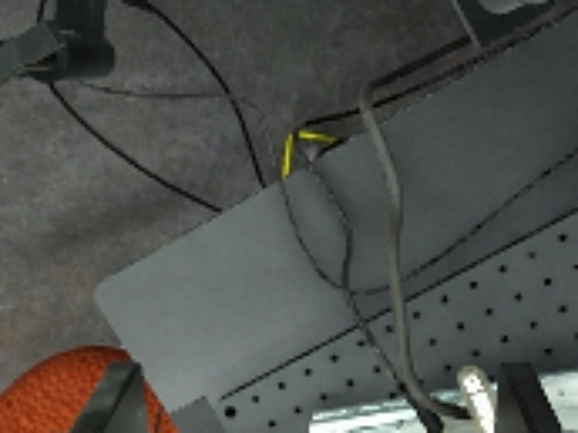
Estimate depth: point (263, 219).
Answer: 62.5 cm
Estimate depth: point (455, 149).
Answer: 59.0 cm
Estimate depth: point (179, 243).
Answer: 64.1 cm
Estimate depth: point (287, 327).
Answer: 64.0 cm
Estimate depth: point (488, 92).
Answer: 57.8 cm
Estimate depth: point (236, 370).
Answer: 65.5 cm
